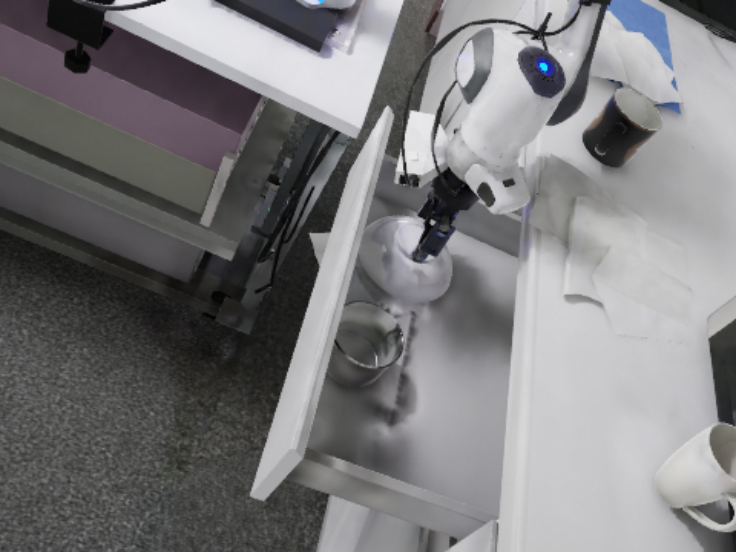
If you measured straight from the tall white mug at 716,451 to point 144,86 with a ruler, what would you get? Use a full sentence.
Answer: From the tall white mug at 716,451 to point 144,86 it is 1.087 m.
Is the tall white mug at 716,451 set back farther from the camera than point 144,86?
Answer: no
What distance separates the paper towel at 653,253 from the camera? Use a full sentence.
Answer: Relative to the camera, the paper towel at 653,253 sits at a depth of 1.107 m.
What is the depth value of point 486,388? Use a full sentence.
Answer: Point 486,388 is at a depth of 1.099 m.
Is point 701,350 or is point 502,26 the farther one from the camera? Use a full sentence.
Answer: In terms of distance to the camera, between point 701,350 and point 502,26 the larger belongs to point 502,26.
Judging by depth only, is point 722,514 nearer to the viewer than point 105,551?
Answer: yes
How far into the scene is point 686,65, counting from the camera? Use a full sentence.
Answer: From the viewpoint of this photo, point 686,65 is 1.533 m away.
